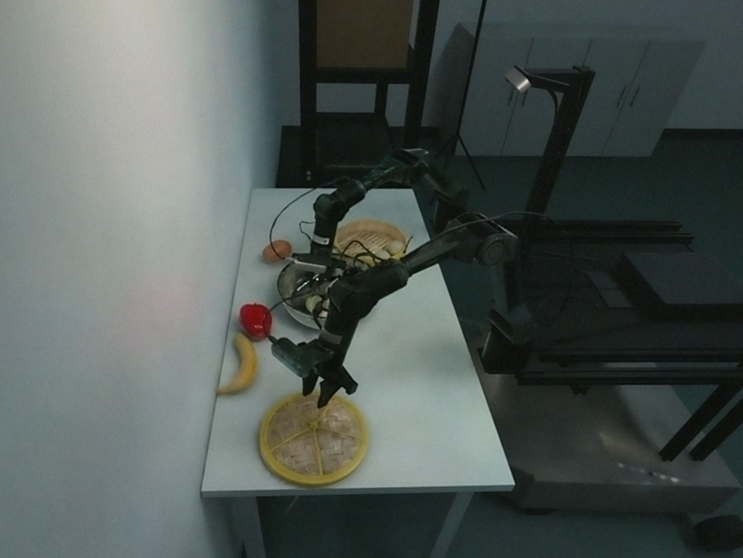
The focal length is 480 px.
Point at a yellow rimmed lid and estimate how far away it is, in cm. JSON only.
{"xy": [303, 439], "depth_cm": 94.1}
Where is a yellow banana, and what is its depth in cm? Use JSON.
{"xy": [248, 372], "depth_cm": 106.7}
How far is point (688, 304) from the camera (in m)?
1.24
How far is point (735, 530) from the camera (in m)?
1.48
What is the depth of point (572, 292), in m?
1.37
